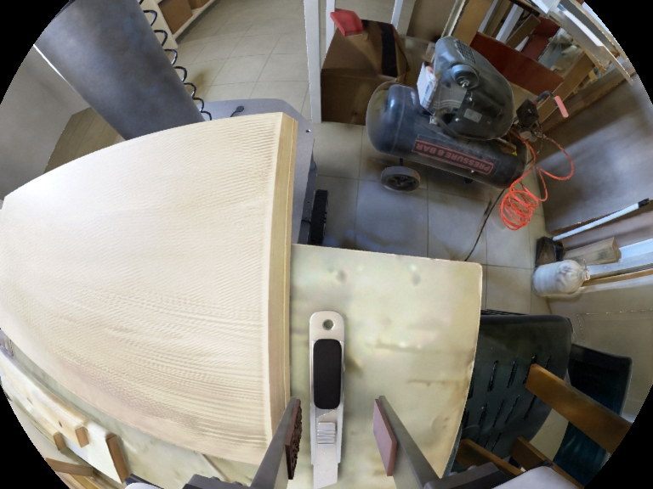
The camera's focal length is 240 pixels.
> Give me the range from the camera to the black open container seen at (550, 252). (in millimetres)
Approximately 954 mm
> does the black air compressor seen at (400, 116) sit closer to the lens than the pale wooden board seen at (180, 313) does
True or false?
False
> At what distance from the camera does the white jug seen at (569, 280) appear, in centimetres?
Approximately 67.0 cm
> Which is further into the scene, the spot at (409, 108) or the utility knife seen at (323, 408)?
The spot at (409, 108)
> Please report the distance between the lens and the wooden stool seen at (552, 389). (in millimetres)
Approximately 252 mm
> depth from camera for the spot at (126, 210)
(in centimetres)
Approximately 16.0 cm
